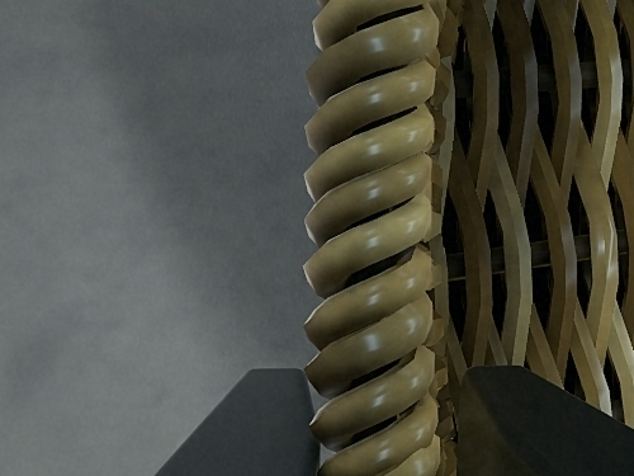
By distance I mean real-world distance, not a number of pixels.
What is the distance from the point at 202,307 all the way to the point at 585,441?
14.3 cm

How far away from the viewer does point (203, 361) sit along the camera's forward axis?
23.2 cm

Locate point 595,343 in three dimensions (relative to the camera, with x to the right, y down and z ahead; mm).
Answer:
(27, 10, 153)

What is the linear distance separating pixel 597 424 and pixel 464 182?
5.1 cm

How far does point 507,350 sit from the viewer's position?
0.483 ft

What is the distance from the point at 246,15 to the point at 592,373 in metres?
0.106

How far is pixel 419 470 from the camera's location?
0.088 m

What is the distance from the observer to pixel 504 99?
0.153 metres

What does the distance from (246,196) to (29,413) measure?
4.7cm

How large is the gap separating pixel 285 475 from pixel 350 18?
26 millimetres

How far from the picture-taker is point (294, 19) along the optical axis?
243 millimetres

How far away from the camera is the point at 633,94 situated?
0.509 ft

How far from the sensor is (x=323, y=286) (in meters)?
0.091

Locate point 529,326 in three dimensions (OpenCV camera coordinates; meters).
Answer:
(0.020, 0.008, 0.149)

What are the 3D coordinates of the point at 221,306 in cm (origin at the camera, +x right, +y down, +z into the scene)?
(-1.4, 1.0, 23.4)

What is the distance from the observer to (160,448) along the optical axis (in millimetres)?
228

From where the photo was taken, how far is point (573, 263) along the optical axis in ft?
0.488
